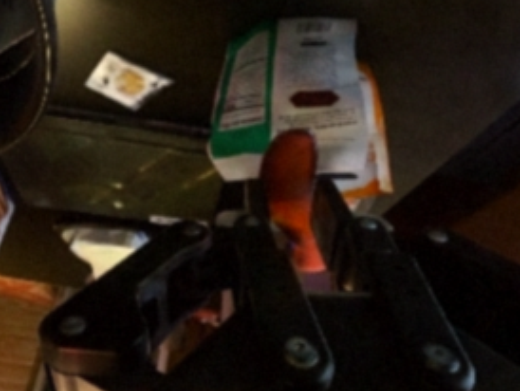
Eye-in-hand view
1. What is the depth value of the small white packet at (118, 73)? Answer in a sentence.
I'd estimate 53.2 centimeters.
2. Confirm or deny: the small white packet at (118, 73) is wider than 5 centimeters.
yes
